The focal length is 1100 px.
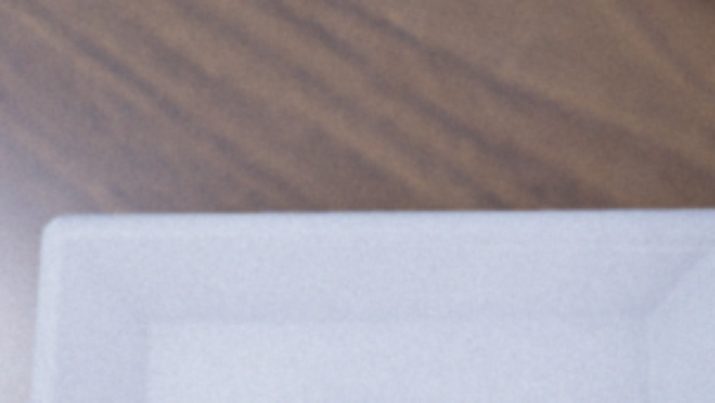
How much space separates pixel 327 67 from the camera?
151 millimetres

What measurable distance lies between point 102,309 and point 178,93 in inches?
2.84

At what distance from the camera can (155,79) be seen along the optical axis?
15.2cm

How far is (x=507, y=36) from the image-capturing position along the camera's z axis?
0.151 meters

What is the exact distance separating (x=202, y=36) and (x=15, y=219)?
35 millimetres

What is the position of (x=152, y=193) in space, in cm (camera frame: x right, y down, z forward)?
(-2.7, -0.1, 14.9)

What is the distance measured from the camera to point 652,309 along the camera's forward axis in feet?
0.273

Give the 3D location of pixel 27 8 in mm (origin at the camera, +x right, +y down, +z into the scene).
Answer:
(-46, -27, 155)

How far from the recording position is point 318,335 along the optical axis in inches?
3.31

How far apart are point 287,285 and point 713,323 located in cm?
3.2

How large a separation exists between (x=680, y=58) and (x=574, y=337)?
0.257ft

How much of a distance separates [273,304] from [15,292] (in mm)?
74

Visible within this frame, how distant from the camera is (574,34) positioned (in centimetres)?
15.1

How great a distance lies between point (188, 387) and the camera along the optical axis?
84 mm

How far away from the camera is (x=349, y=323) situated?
0.084 metres

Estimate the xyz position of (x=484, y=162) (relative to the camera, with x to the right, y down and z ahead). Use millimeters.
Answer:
(17, -5, 148)

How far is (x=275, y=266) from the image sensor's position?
0.273 feet
